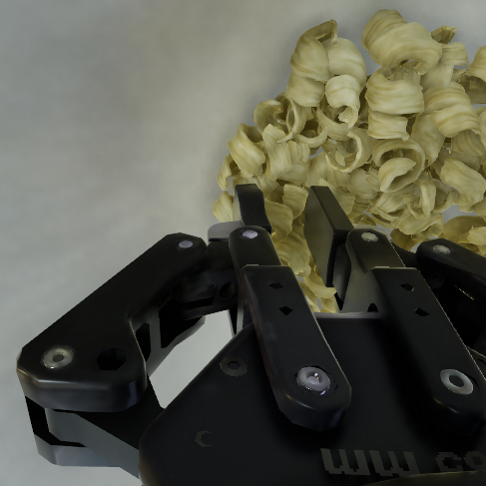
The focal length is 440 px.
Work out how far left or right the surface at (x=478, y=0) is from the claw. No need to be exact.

right: 7 cm

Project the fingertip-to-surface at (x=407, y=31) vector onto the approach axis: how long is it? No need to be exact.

2 cm

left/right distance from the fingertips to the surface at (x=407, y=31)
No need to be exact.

right: 4 cm

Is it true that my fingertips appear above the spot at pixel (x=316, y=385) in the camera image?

yes

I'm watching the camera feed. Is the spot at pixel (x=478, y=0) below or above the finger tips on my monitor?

above

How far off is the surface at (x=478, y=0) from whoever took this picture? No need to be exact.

16 cm

